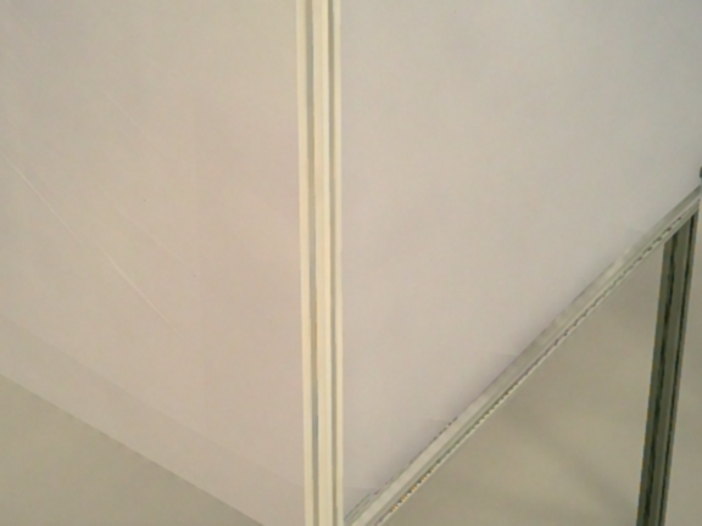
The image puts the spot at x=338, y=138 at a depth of 309 cm.
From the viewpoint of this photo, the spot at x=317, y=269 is 319 cm away.
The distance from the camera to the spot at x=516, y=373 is 375 cm.
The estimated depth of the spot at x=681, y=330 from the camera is 424 cm.
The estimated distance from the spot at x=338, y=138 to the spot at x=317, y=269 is 16 cm.
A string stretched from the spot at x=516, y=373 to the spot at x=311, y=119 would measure 77 cm.
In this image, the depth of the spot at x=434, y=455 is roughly 366 cm.
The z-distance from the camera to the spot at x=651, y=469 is 443 cm.
